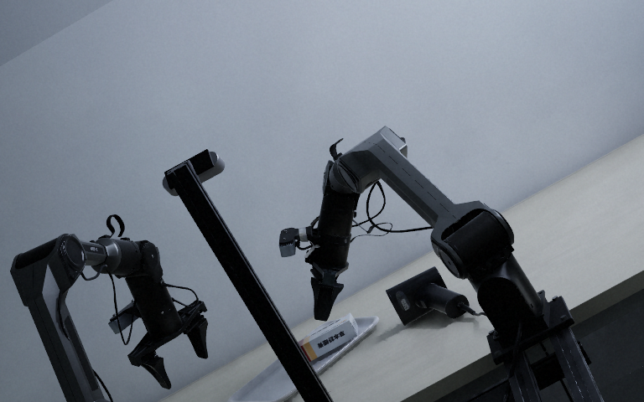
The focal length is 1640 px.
Pixel <50, 131> sits 3.04 meters from the camera.
Depth comparison of pixel <581, 388> and pixel <6, 272>: the farther is pixel <6, 272>.
Weighing pixel <587, 87> against pixel <506, 282> for camera distance, the nearer is pixel <506, 282>.
The depth at pixel <108, 111> is 3.03 meters.
The distance between the lens and pixel <310, 25> is 2.99 meters.
The 3D distance between pixel <581, 388> and pixel <50, 131> comes to 1.34 meters.
Between pixel <6, 272> and pixel <506, 282>, the distance is 1.20 meters.
